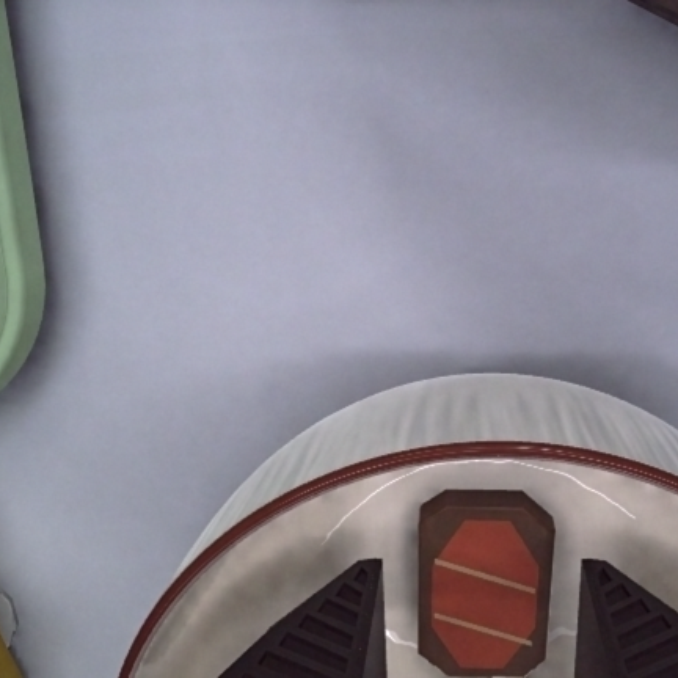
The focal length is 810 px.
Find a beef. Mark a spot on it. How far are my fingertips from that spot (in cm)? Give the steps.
Where the fingertips would meet: pixel (481, 617), depth ≈ 15.1 cm
Beef: pixel (459, 611), depth ≈ 16.3 cm
Forward = object depth − fingertip depth = 16.3 − 15.1 = 1.2 cm
Right of the fingertips ≈ -0.4 cm
Down from the fingertips ≈ 0.3 cm
Straight-line distance = √(forward² + right² + down²) = √(1.2² + (-0.4)² + 0.3²) = 1.3 cm
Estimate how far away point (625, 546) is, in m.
0.164
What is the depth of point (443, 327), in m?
0.162
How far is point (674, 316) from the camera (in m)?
0.162
